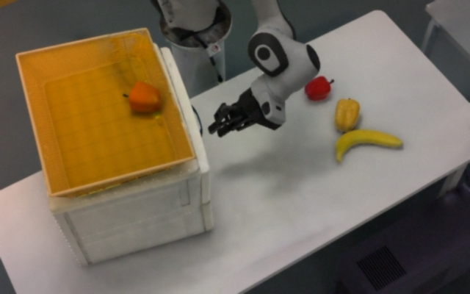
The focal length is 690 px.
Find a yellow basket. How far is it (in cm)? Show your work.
Position in the image: (79, 120)
Edges: (33, 128), (173, 95)
Size in the image = sqrt((173 - 33)^2 + (128 - 95)^2) = 144 px
Real size ≈ 33.0 cm
Depth = focal length * real size / size in the image = 690 * 33.0 / 144 = 158.1 cm
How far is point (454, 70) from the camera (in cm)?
309.5
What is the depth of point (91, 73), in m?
1.736
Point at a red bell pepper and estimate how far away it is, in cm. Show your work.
Position in the image: (320, 90)
Edges: (312, 100), (322, 76)
Size in the image = sqrt((322 - 312)^2 + (100 - 76)^2) = 26 px
Real size ≈ 7.7 cm
Depth = focal length * real size / size in the image = 690 * 7.7 / 26 = 204.3 cm
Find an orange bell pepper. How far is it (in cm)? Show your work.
Position in the image: (136, 96)
Edges: (141, 81), (141, 111)
Size in the image = 111 - 81 = 30 px
Real size ≈ 7.0 cm
Depth = focal length * real size / size in the image = 690 * 7.0 / 30 = 161.0 cm
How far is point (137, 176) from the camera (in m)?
1.552
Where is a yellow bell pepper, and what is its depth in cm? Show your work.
Position in the image: (346, 121)
Edges: (342, 131), (350, 99)
Size in the image = sqrt((350 - 342)^2 + (131 - 99)^2) = 33 px
Real size ≈ 9.6 cm
Depth = focal length * real size / size in the image = 690 * 9.6 / 33 = 200.7 cm
